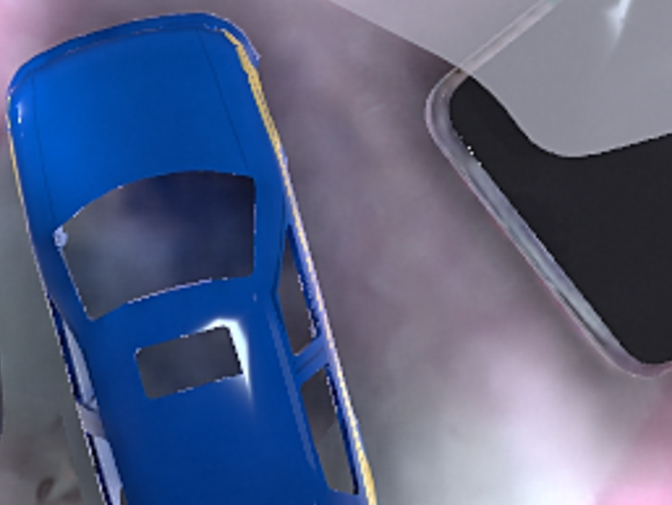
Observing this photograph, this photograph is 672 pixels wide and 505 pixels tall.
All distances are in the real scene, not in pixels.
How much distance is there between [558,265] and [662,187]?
2.6cm

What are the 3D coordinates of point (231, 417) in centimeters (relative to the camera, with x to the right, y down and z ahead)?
(-1.8, 2.8, 18.3)

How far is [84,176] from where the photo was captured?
0.19m

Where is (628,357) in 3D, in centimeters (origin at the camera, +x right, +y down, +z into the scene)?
(5.9, 2.1, 21.4)

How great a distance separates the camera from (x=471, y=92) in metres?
0.21

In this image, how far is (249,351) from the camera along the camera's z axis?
182mm

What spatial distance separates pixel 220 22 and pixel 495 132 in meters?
0.06

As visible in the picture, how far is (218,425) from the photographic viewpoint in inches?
7.20

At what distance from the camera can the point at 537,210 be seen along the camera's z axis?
209 millimetres

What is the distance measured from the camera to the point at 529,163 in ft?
0.68

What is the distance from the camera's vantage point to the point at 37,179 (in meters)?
0.19

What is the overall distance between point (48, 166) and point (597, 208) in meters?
0.11

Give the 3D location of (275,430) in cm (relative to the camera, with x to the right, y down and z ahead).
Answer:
(-1.0, 3.0, 18.4)

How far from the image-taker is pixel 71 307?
0.607 ft

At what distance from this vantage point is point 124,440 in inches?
7.19
